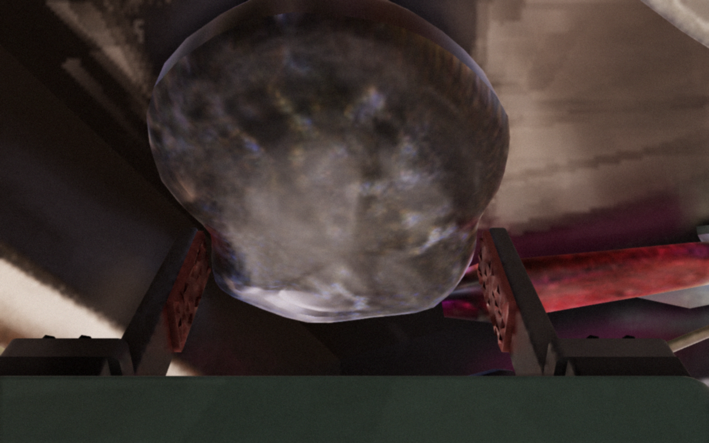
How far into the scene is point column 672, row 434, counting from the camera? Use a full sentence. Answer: Looking through the camera, point column 672, row 434 is about 11.4cm away.
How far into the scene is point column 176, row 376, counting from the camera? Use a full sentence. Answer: Looking through the camera, point column 176, row 376 is about 12.7cm away.
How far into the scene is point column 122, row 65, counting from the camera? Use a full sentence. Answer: Looking through the camera, point column 122, row 65 is about 18.5cm away.
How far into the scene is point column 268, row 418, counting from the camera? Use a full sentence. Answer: Looking through the camera, point column 268, row 418 is about 11.7cm away.
